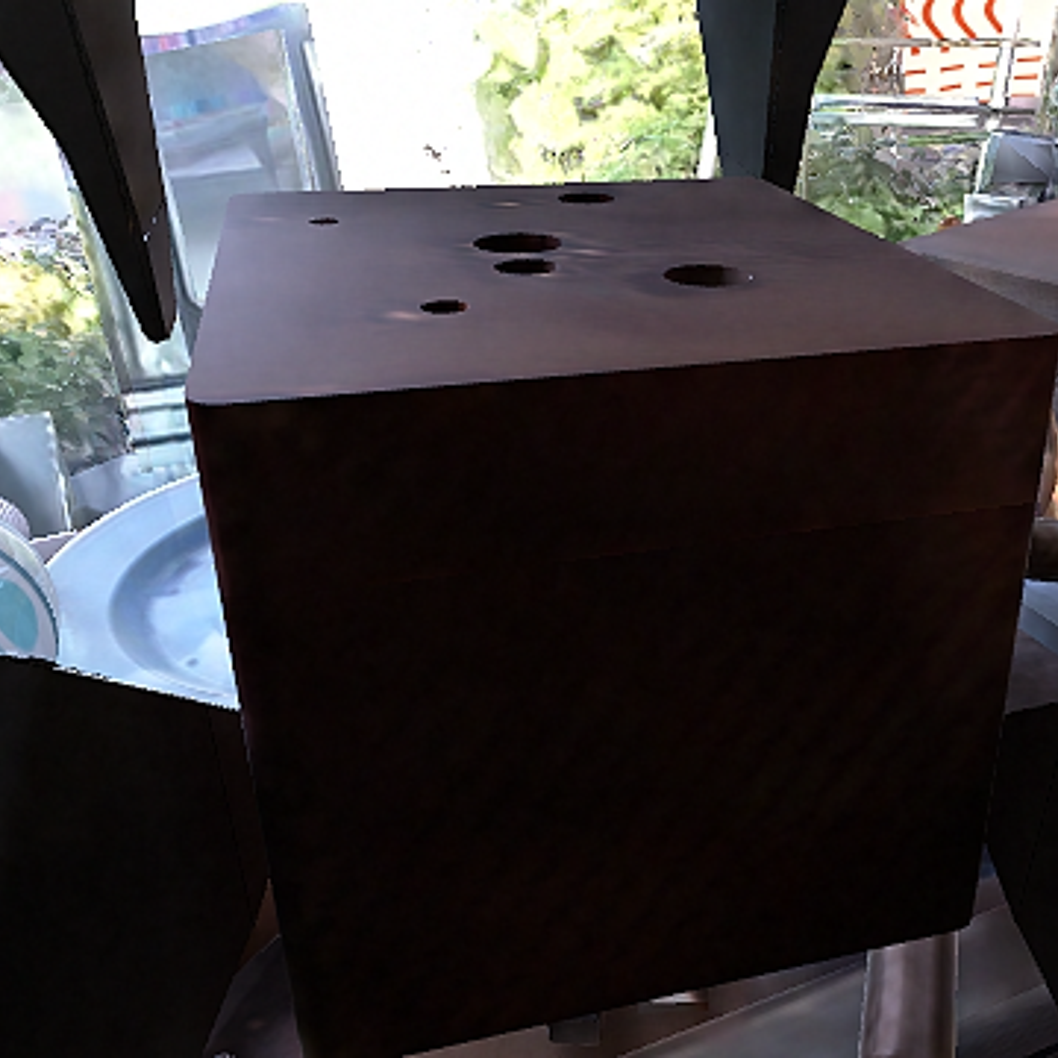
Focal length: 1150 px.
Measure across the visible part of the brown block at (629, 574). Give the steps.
Physical size ≈ 8.5 cm
Endpoints: (617, 182), (644, 1001)
Apparent size = √((644 - 617)² + (1001 - 182)²) = 819 px
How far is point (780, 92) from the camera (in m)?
0.163
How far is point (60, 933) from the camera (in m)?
0.069
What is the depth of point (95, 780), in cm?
7.3
